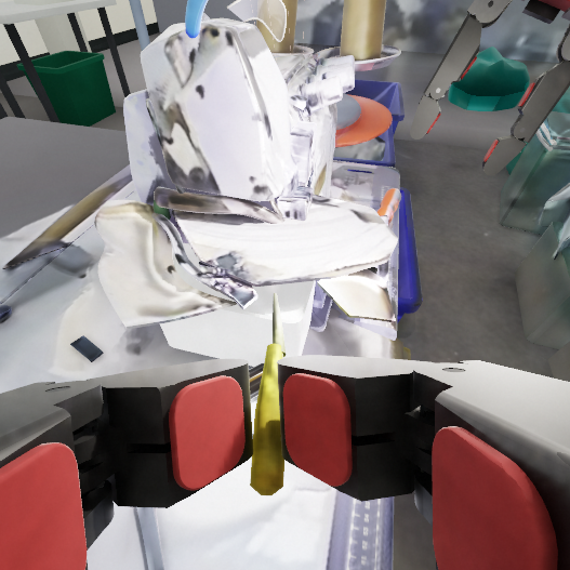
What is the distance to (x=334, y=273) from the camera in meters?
0.275

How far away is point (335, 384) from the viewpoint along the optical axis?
3.60 inches

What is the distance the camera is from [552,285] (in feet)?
4.247

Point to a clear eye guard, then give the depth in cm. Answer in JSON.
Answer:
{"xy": [263, 11], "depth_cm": 25.7}

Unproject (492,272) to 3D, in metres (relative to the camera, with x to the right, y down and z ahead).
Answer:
(1.094, -0.034, 1.676)

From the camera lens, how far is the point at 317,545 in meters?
0.220

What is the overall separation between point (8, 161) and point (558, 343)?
1.901 m

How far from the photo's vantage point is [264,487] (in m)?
0.110

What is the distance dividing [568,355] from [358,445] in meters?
1.522

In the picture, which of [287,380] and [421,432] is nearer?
[421,432]

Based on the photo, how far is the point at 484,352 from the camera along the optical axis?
1.281m

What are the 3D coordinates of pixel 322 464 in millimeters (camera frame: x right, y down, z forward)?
(12, 59, 92)

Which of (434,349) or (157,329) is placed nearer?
(157,329)

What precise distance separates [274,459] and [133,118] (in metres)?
0.330

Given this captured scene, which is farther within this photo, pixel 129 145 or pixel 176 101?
pixel 129 145

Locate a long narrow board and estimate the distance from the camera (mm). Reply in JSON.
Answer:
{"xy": [75, 220], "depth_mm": 563}

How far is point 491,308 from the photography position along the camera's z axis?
57.98 inches

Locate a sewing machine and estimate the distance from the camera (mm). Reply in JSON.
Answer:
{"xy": [237, 153], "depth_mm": 275}

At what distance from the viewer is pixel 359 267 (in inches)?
11.09

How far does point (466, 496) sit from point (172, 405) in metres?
0.077
